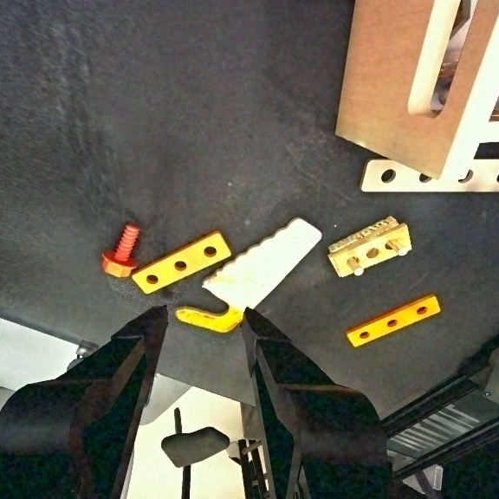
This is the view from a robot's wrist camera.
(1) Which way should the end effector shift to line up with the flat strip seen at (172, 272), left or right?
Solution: Left
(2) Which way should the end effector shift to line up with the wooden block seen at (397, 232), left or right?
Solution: Right
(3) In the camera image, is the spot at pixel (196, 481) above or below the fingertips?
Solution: Below
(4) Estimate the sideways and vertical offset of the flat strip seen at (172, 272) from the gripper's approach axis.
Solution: Left by 4.0 cm, down by 5.1 cm
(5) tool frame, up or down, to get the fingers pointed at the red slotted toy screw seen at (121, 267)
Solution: Down
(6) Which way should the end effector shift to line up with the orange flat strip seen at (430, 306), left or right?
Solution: Right
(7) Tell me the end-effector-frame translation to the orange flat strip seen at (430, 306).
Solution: Right by 26.3 cm, down by 10.5 cm, forward by 17.5 cm
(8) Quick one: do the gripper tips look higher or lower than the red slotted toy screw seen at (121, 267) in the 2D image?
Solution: Lower
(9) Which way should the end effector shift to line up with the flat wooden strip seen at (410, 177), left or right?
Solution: Right
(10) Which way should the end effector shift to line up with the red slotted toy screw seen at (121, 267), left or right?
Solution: Left
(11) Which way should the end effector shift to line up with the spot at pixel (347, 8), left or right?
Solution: Right
